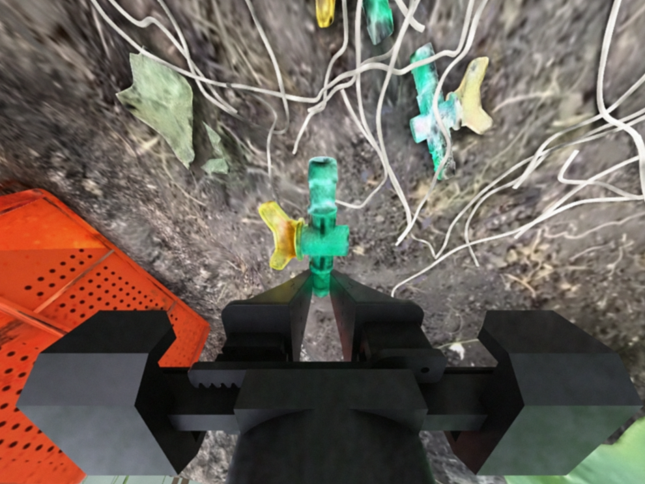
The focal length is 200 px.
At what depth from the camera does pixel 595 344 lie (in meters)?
0.065

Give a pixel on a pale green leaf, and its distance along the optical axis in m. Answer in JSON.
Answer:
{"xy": [166, 98], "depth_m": 0.173}

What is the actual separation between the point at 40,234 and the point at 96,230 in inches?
2.05

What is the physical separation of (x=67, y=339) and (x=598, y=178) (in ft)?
1.161

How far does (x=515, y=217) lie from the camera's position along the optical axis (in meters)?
0.209

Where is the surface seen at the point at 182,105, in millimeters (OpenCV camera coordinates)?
(-126, -122, 172)

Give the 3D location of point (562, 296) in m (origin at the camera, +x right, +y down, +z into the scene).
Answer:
(0.286, 0.065, 0.245)

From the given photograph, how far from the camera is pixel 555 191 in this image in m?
0.189

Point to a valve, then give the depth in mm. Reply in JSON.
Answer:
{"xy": [321, 177], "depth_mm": 98}

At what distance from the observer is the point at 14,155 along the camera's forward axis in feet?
0.723

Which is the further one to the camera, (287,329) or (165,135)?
(165,135)

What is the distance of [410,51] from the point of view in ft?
0.494

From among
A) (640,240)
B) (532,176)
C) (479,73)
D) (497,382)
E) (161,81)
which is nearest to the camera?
(497,382)

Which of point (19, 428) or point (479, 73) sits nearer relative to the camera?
point (479, 73)

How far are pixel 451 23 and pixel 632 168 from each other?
0.647 ft

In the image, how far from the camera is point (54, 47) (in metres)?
0.156

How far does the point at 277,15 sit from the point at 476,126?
0.171 m

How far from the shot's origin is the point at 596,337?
0.239 meters

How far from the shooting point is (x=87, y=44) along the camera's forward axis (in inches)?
6.24
